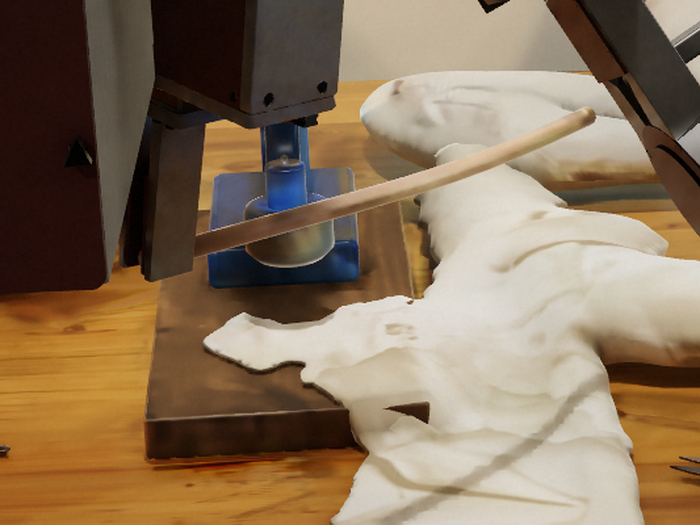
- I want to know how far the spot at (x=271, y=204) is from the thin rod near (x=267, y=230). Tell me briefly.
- About 244 mm, straight-line.
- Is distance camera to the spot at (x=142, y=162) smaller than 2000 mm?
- Yes.
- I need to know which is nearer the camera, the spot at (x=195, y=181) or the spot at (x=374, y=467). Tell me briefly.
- Looks like the spot at (x=195, y=181).
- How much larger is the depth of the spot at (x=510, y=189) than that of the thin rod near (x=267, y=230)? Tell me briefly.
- 407 mm farther.
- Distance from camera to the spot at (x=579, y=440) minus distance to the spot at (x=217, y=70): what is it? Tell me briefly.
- It's 272 mm deeper.
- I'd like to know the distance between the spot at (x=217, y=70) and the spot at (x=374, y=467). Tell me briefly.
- My estimate is 325 mm.
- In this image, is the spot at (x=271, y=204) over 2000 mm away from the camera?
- No.
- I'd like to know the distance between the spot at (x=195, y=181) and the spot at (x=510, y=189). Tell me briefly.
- Close to 482 mm.
